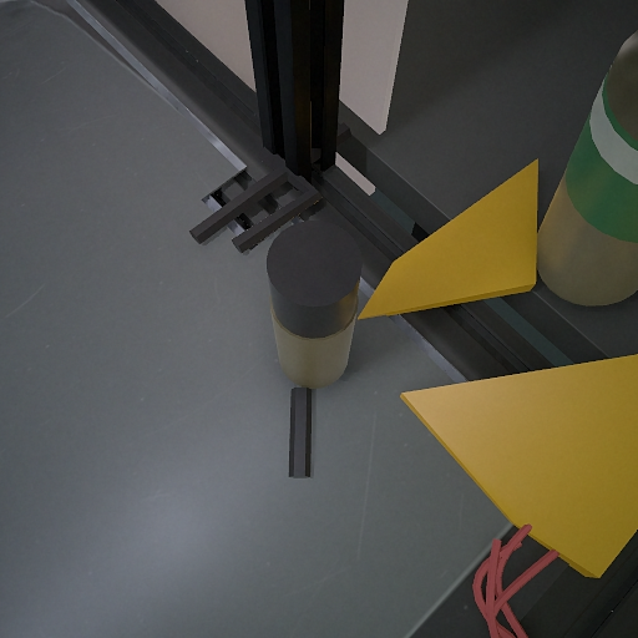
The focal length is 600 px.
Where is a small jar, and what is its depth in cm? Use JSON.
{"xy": [323, 274], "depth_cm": 19.7}
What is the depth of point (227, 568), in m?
0.258
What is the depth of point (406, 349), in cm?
29.5
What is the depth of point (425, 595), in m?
0.255
